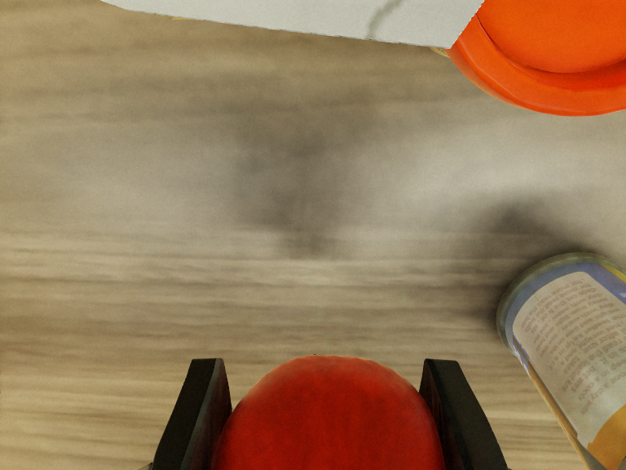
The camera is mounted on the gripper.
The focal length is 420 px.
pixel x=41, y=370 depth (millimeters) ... 156
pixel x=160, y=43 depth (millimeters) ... 111
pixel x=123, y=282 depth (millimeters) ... 141
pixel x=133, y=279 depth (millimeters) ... 141
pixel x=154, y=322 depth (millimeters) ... 148
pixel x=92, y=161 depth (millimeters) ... 124
